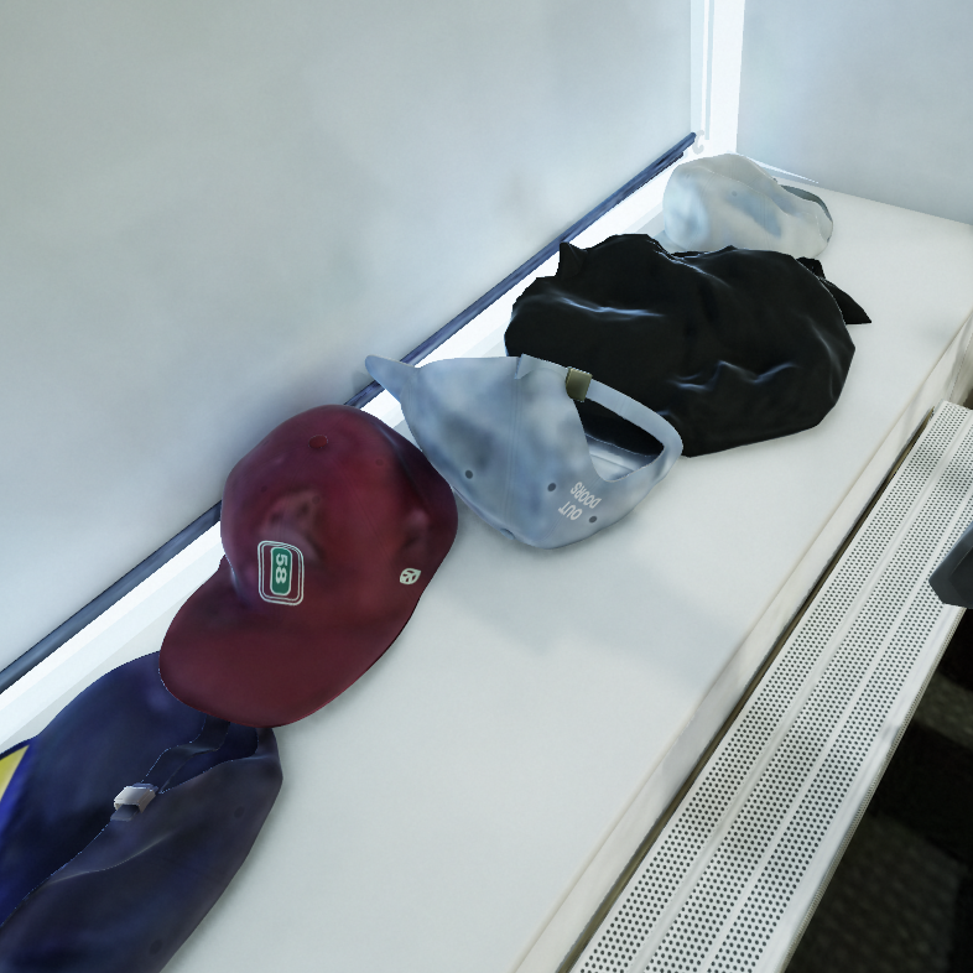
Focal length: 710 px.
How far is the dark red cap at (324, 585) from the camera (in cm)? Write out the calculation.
Physical span ≈ 15.9 cm
Edge pixels: (220, 525), (402, 630)
Apparent span = √((402 - 220)² + (630 - 525)²) = 210 px
Depth = focal length · physical span / apparent span = 710 · 15.9 / 210 = 53.8 cm
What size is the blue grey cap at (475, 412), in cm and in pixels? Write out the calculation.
Physical span ≈ 24.4 cm
Edge pixels: (378, 355), (634, 506)
Apparent span = √((634 - 378)² + (506 - 355)²) = 297 px
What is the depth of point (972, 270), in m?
0.778
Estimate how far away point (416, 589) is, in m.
0.559
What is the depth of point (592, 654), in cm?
51.1
